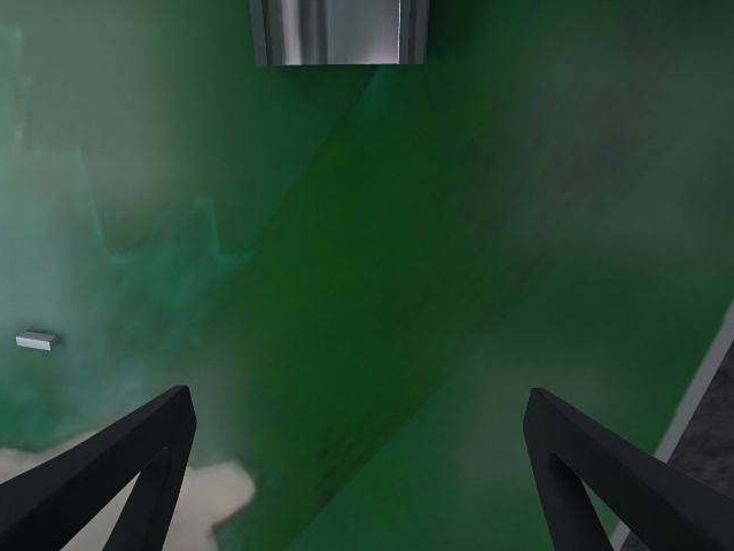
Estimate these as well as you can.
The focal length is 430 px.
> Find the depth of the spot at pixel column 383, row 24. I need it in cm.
16.8 centimeters
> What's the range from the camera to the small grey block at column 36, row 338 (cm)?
25.7 centimeters
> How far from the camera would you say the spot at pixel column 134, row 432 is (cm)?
8.1 centimeters
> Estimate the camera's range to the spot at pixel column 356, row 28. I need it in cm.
16.9 centimeters
